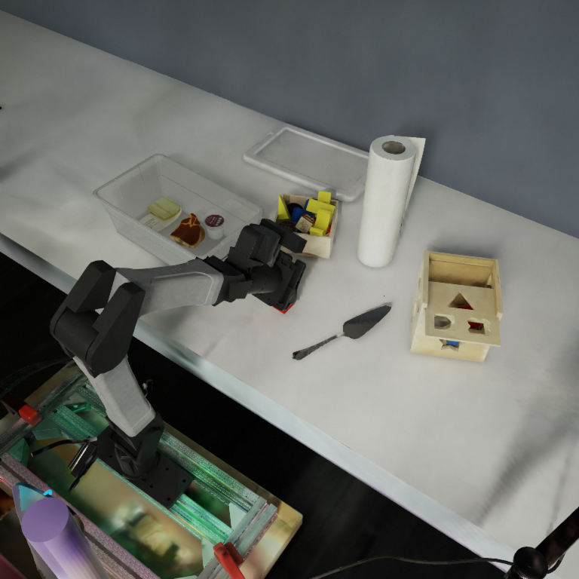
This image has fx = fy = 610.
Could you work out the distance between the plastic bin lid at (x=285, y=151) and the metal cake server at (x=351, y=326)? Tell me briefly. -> Roughly 0.61 meters.
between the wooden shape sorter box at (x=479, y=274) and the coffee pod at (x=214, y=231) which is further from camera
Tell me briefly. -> The coffee pod, by depth.
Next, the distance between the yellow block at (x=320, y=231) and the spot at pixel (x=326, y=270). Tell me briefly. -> Straight line: 0.09 meters.
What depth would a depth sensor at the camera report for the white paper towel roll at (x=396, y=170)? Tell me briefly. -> 1.15 meters from the camera.
